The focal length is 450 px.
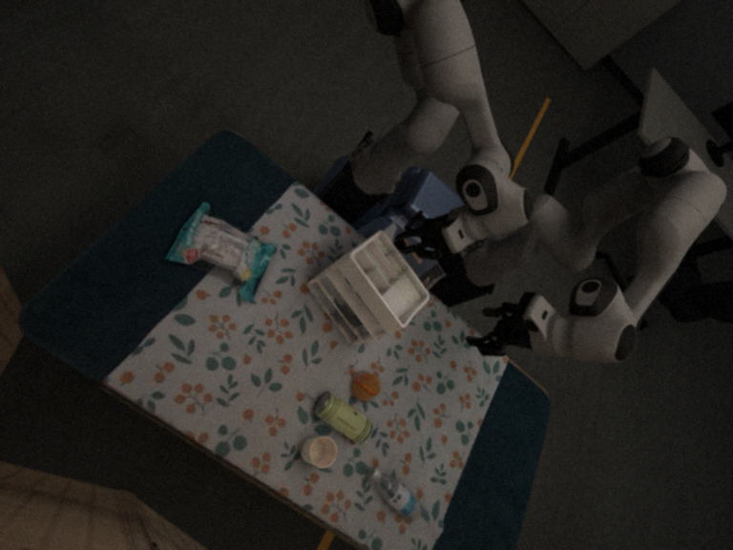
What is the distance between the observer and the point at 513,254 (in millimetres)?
1385

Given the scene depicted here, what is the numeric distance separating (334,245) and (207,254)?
36.7 centimetres

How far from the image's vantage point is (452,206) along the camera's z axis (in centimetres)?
156.4

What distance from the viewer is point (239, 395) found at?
1061mm

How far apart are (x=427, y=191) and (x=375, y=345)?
56.5cm

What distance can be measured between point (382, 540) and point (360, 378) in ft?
1.320

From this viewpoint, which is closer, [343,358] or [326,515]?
[326,515]

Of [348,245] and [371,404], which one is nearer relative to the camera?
[371,404]

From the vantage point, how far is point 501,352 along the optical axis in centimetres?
98.2

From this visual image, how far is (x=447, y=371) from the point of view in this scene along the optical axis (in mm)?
1388

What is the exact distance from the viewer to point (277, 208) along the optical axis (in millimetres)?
1251

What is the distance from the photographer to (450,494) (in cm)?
127.2

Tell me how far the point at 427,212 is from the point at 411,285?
40.7cm

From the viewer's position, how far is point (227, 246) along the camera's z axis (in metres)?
1.116

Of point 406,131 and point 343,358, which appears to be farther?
point 343,358

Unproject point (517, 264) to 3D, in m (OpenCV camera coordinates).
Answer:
(0.471, -0.031, 1.406)

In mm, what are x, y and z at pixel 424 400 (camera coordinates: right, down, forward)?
(169, 367, 1318)
